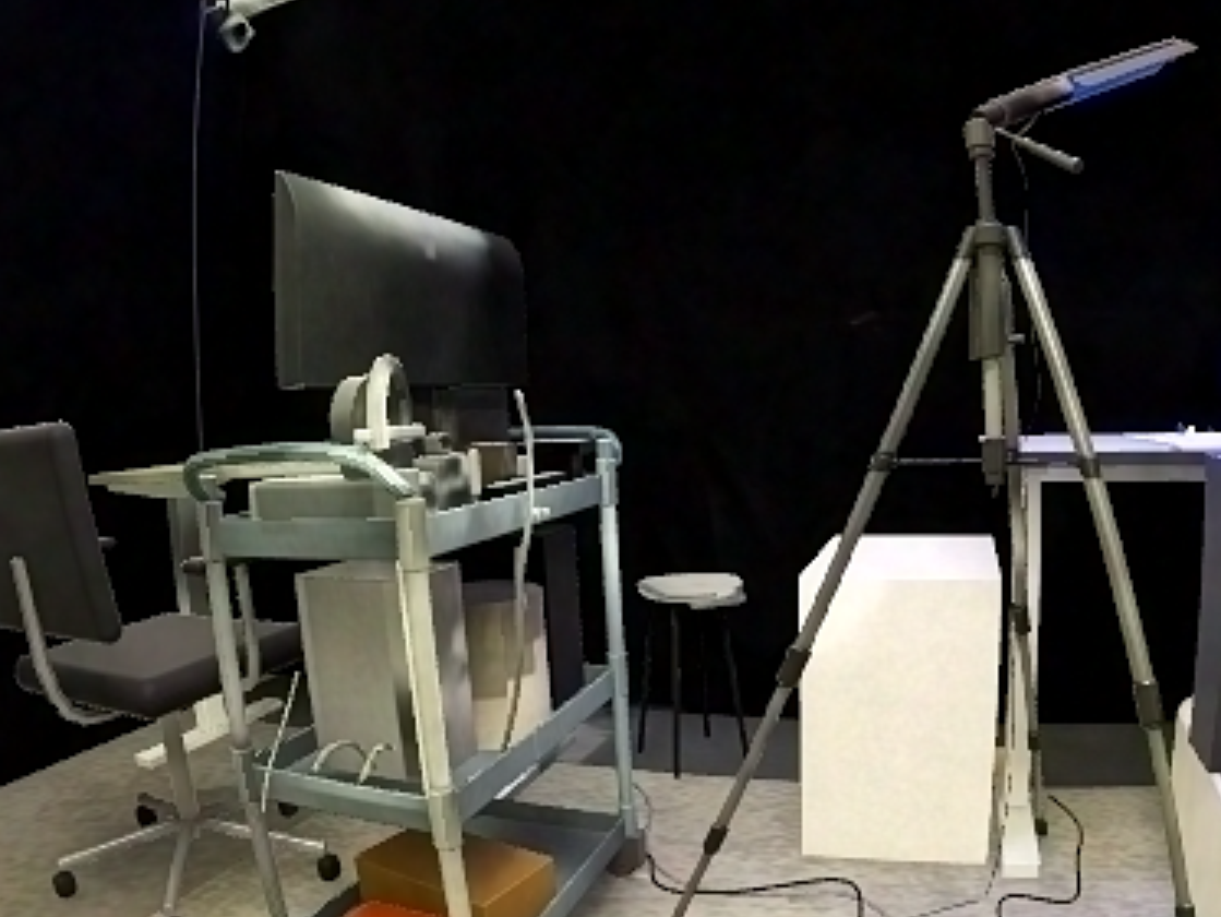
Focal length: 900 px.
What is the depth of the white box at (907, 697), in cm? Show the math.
Physical span ≈ 35.7 cm
Endpoints: (802, 694), (998, 701)
Apparent span = √((998 - 802)² + (701 - 694)²) = 196 px
Depth = focal length · physical span / apparent span = 900 · 35.7 / 196 = 163.9 cm
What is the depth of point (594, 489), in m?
1.471
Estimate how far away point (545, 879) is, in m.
1.285
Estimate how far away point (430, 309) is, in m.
1.236
